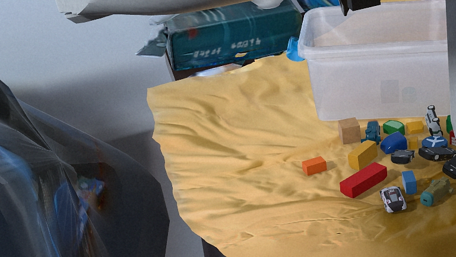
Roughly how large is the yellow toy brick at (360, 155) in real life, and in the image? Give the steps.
True span ≈ 5.5 cm
Opposite edges: (349, 165), (376, 144)
Span in pixels = √((376 - 349)² + (165 - 144)²) = 34 px
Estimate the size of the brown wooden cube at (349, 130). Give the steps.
True span ≈ 4.0 cm
Opposite edges: (347, 118), (351, 142)
Span in pixels = √((351 - 347)² + (142 - 118)²) = 24 px
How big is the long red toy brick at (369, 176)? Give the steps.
True span ≈ 8.1 cm
Opposite edges: (342, 193), (386, 166)
Span in pixels = √((386 - 342)² + (193 - 166)²) = 52 px
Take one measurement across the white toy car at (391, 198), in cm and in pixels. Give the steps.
True span ≈ 2.8 cm
Opposite edges: (384, 202), (402, 195)
Span in pixels = √((402 - 384)² + (202 - 195)²) = 19 px
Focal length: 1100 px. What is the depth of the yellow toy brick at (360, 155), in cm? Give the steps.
Depth = focal length · true span / span in pixels = 1100 · 5.5 / 34 = 177.9 cm
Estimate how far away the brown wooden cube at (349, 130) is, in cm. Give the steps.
Depth = focal length · true span / span in pixels = 1100 · 4.0 / 24 = 183.3 cm
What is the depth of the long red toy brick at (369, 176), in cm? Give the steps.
Depth = focal length · true span / span in pixels = 1100 · 8.1 / 52 = 171.3 cm
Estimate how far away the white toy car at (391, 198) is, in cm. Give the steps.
Depth = focal length · true span / span in pixels = 1100 · 2.8 / 19 = 162.1 cm
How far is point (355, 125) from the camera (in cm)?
175.1
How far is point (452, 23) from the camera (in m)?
1.150
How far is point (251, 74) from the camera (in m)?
1.990
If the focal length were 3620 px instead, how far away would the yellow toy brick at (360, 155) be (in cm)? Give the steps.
Depth = focal length · true span / span in pixels = 3620 · 5.5 / 34 = 585.6 cm
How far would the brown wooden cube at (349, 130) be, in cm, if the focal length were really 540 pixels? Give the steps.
Depth = focal length · true span / span in pixels = 540 · 4.0 / 24 = 90.0 cm
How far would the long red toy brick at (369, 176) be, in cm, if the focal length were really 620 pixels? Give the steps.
Depth = focal length · true span / span in pixels = 620 · 8.1 / 52 = 96.6 cm
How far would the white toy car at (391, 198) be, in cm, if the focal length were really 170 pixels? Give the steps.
Depth = focal length · true span / span in pixels = 170 · 2.8 / 19 = 25.1 cm
